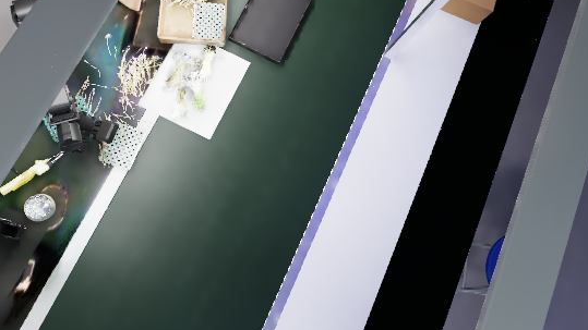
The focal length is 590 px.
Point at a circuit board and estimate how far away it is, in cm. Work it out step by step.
Position in the image: (218, 37)
Edge pixels: (206, 39), (208, 3)
Size in pixels = sqrt((208 - 206)^2 + (39 - 3)^2) = 36 px
True size: about 12.6 cm
Distance = focal length * true size / size in pixels = 590 * 12.6 / 36 = 206.5 cm
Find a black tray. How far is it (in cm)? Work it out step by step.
Position in the image: (266, 8)
Edge pixels: (245, 4), (296, 30)
Size in pixels = sqrt((296 - 245)^2 + (30 - 4)^2) = 57 px
True size: about 19.4 cm
Distance = focal length * true size / size in pixels = 590 * 19.4 / 57 = 200.8 cm
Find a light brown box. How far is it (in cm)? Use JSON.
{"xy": [174, 22], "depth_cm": 196.3}
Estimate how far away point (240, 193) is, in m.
1.866
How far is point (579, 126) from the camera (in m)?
1.254
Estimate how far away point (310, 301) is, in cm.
182.5
